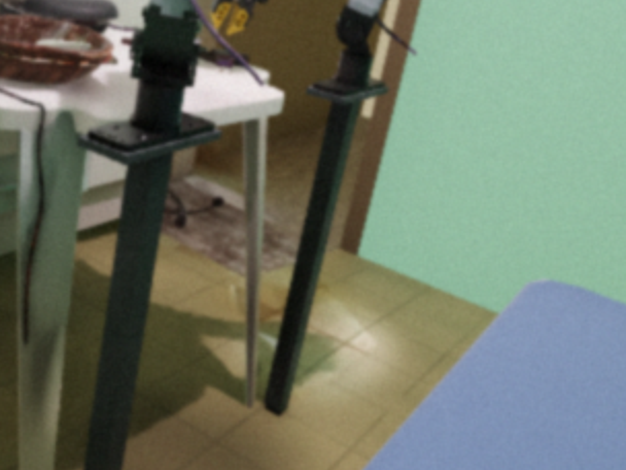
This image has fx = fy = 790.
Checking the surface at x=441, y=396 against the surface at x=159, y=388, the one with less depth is the surface at x=441, y=396.
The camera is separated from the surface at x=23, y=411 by 1.20 m.
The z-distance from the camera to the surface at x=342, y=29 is 1.48 m.
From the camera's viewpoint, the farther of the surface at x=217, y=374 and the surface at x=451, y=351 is the surface at x=451, y=351.
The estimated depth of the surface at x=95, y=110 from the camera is 1.12 m.
